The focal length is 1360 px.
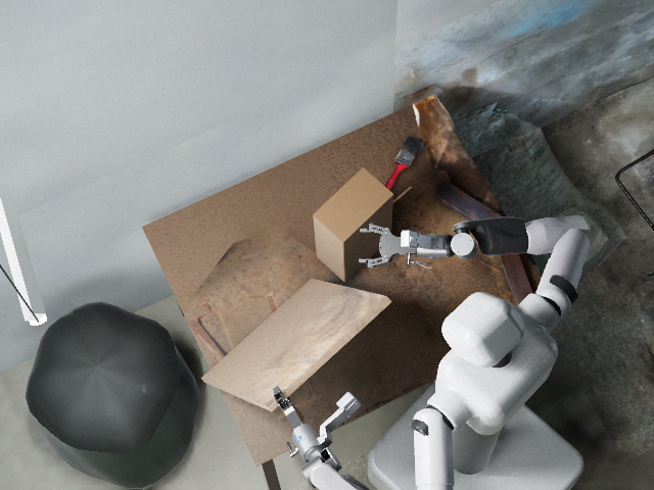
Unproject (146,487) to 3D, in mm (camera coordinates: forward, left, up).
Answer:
(4360, 576, -776)

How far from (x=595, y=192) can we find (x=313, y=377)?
4.847ft

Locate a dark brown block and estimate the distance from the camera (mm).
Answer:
[450, 199], 3967 mm

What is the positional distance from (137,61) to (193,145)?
539mm

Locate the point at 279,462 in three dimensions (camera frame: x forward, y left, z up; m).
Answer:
(4.408, 0.154, -0.705)

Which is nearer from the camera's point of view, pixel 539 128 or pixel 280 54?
pixel 280 54

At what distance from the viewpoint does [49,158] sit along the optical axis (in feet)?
11.39

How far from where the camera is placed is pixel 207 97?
3575 millimetres

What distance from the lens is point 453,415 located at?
3.19 m

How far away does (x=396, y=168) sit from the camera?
4.02 meters

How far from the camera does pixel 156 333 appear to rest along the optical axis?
13.216ft

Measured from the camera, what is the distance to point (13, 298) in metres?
4.09

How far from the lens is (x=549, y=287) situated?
330.3 centimetres

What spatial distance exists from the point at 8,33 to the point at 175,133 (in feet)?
2.60

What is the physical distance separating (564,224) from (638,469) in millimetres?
1244

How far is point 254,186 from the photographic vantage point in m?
4.02

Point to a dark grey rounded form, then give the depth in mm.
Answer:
[120, 373], 3945 mm

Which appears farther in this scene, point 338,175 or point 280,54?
point 338,175

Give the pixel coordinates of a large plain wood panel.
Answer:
[316,325]

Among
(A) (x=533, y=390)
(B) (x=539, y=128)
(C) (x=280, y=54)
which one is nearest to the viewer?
(A) (x=533, y=390)

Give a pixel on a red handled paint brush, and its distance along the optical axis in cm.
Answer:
(414, 146), 404.4 cm
